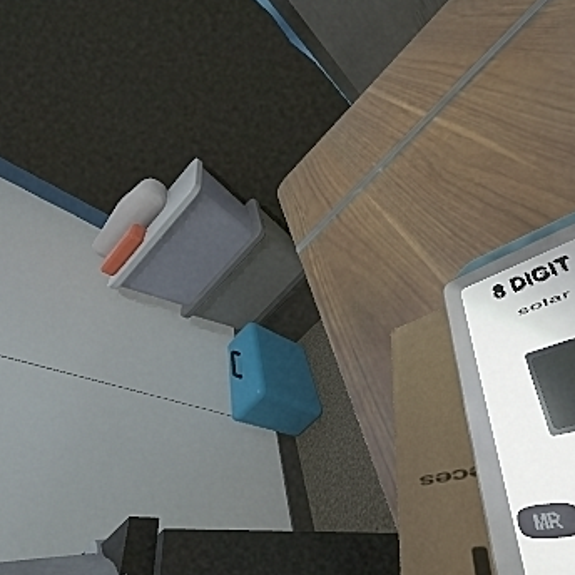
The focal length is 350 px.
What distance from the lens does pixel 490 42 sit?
0.331m

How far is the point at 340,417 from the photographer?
1.394 m

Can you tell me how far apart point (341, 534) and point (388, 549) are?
0.330 ft

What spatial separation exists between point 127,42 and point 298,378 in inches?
55.32

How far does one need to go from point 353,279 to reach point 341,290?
0.051 ft

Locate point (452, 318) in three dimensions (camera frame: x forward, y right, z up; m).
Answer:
(0.059, 0.032, -0.006)

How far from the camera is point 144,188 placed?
154.0cm

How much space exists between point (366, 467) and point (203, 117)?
152.7cm

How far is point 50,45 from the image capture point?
1.466m

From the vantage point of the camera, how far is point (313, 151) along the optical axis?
570mm

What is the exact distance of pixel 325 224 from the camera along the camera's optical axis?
0.417m

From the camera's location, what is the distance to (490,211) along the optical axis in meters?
0.227

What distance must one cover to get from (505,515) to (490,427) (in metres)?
0.011

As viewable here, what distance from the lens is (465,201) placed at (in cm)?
25.2

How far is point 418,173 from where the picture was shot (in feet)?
1.052

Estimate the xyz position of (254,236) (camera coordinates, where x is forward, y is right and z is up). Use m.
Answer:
(1.497, -0.070, 0.203)

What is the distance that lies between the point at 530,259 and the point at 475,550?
0.079 meters

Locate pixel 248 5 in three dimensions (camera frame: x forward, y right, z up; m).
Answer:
(1.401, -0.087, 1.052)
